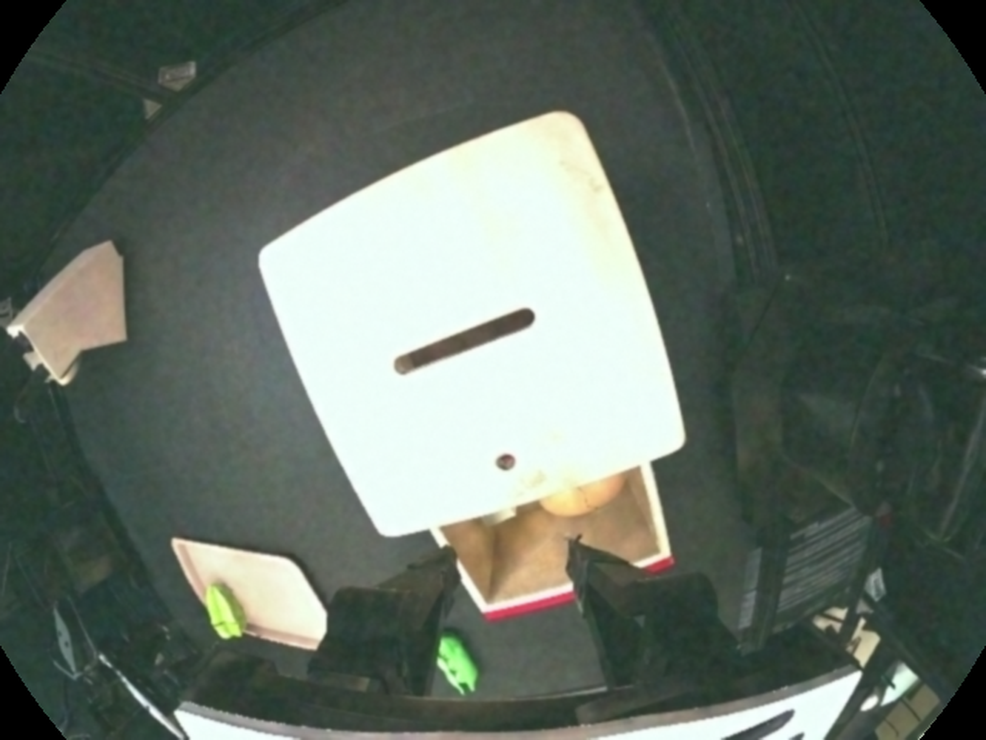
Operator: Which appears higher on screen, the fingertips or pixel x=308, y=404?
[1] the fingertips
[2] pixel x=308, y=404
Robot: [2]
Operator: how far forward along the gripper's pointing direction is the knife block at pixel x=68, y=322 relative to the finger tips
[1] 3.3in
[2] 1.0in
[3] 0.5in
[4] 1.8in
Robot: [4]
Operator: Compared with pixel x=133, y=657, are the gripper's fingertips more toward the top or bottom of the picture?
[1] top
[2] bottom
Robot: [1]
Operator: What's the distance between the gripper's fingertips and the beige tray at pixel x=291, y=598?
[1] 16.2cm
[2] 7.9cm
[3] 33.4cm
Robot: [3]
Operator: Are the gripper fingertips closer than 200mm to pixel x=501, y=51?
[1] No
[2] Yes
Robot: [1]
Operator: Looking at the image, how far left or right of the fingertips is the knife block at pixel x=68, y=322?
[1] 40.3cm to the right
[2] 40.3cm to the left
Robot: [2]
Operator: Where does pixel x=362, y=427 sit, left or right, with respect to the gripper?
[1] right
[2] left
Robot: [2]
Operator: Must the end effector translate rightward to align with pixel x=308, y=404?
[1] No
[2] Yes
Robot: [1]
